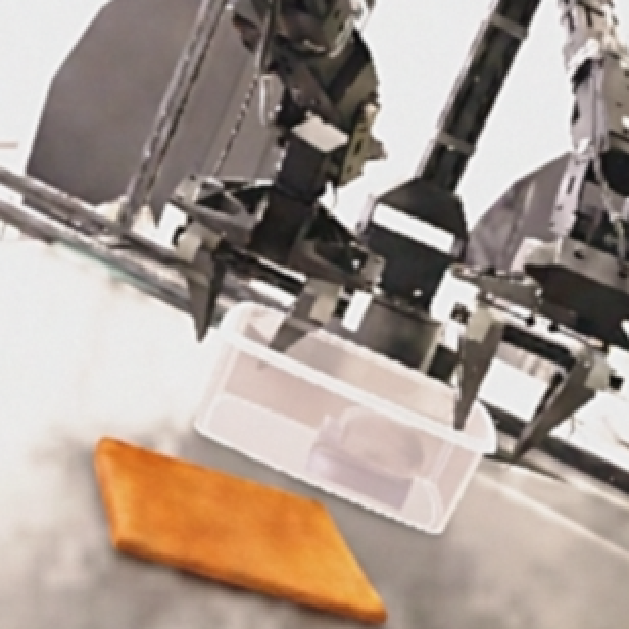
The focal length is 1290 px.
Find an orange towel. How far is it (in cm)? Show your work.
Pixel: (225, 542)
Edges: (100, 489), (361, 570)
Span in pixels = sqrt((361 - 100)^2 + (570 - 489)^2) = 273 px
Real span: about 15.6 cm
Distance from the camera = focal length * real span / span in pixels = 1290 * 15.6 / 273 = 73.7 cm
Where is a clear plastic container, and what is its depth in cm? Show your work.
Pixel: (397, 438)
Edges: (216, 363), (471, 474)
Span in pixels = sqrt((471 - 216)^2 + (474 - 363)^2) = 278 px
Real span: about 18.8 cm
Distance from the camera = focal length * real span / span in pixels = 1290 * 18.8 / 278 = 87.2 cm
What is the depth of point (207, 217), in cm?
85.2
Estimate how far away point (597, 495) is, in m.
1.113
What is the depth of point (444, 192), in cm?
118.3
